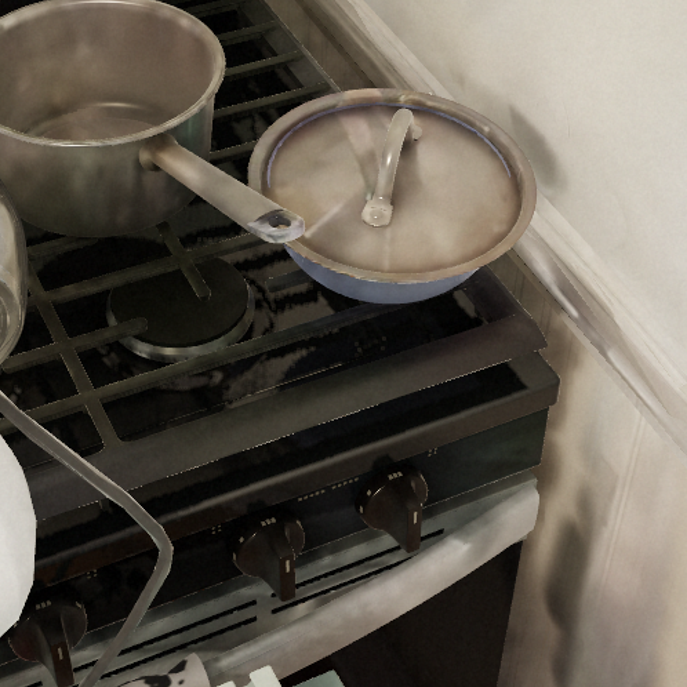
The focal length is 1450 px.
- What distance is the steel saucepan located at (130, 162) from the camera at? I need it in inches.
- That's 38.9 inches.
- Guess how far pixel (289, 95) is from the lens. I need it in inches.
- Approximately 46.3 inches.
- I'm wondering how far the steel saucepan located at (130, 162) is from pixel (490, 93). I need it in inches.
- About 12.2 inches apart.
- distance from camera to the metal pot lid located at (380, 210)? I need it in inches.
- Somewhere near 37.2 inches.
- Give an estimate of the distance between the metal pot lid located at (380, 210) and the stove knob located at (262, 540). I need it in inches.
- ~9.0 inches
